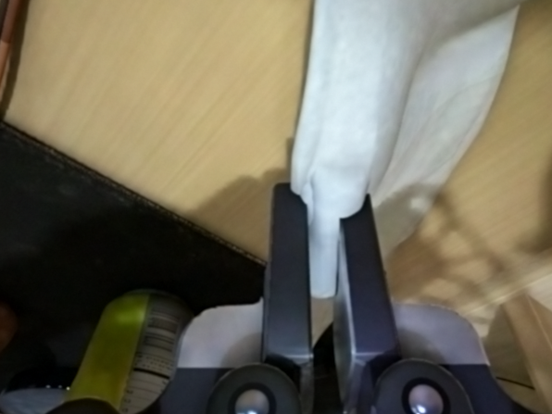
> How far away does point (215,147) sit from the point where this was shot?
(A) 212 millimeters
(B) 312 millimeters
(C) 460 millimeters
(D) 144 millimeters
(A) 212 millimeters
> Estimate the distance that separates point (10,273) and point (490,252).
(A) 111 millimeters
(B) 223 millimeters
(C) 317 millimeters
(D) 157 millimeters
(C) 317 millimeters
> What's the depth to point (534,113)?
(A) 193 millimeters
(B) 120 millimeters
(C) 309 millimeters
(A) 193 millimeters
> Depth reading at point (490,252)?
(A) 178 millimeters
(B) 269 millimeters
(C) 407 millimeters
(B) 269 millimeters
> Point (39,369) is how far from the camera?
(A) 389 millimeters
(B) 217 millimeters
(A) 389 millimeters
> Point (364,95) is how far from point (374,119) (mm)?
5 millimeters
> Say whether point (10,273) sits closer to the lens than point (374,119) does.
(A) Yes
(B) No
(B) No
